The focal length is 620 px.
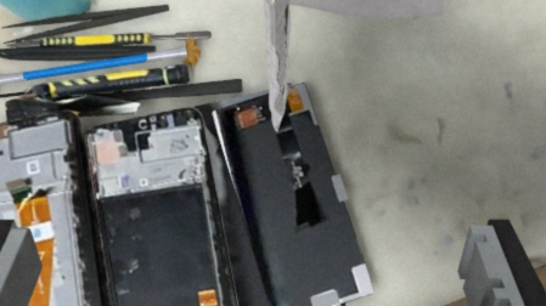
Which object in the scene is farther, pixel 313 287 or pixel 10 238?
pixel 313 287

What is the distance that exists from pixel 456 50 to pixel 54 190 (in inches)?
11.11

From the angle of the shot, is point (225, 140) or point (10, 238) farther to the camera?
point (225, 140)

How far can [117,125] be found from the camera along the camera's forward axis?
0.39 m

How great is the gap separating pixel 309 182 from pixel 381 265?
0.243 ft

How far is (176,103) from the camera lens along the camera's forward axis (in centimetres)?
42.9

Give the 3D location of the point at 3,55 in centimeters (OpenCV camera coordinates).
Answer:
(-19.0, -6.9, 43.3)

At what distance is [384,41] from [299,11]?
6.3 cm

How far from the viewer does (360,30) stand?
43.1 centimetres

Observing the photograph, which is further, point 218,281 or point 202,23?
point 202,23

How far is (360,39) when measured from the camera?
1.411 ft

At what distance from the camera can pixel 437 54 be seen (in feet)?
1.40

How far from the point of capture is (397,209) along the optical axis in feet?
1.36

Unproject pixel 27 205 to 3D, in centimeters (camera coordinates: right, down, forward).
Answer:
(-15.2, 3.3, 38.2)

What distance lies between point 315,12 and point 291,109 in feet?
0.26

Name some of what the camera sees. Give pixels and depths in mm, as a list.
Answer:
- phone assembly (165, 179): 380 mm
- black spudger (200, 91): 425 mm
- precision screwdriver (183, 74): 417 mm
- black phone screen (293, 160): 402 mm

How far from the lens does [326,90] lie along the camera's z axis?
427 millimetres

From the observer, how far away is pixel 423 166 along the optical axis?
41.8cm
